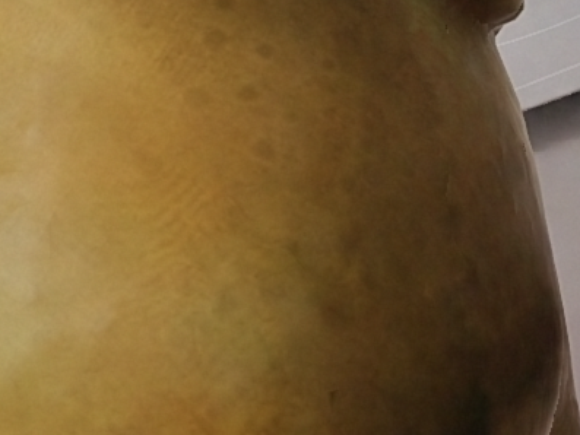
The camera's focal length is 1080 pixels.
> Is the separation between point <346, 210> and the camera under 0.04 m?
no
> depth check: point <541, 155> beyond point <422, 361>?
yes
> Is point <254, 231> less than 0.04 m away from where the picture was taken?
no
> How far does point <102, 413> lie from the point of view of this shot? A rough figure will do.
0.09 m
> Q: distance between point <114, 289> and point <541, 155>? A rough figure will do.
0.27 m
